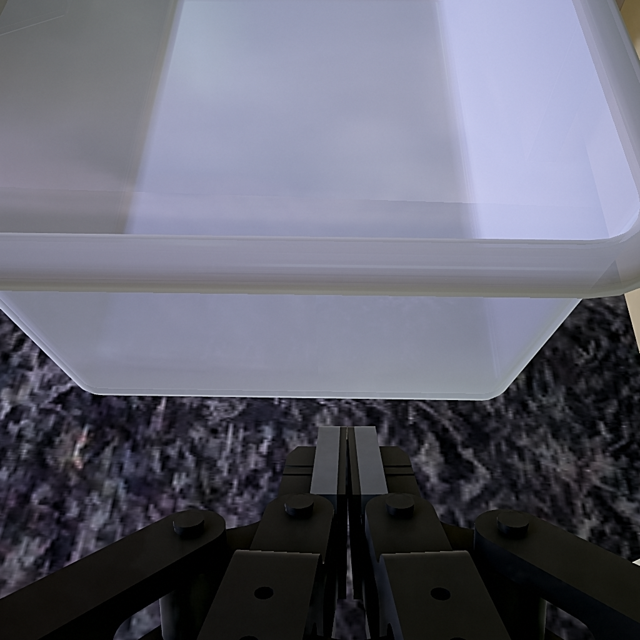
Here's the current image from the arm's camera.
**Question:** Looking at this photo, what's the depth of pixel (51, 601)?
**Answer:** 8.6 centimetres

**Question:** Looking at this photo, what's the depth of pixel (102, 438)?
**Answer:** 32.5 centimetres

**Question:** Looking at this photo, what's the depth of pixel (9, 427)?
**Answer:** 32.7 centimetres

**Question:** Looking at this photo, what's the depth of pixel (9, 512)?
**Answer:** 30.4 centimetres

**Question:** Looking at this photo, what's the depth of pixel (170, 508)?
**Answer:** 30.6 centimetres

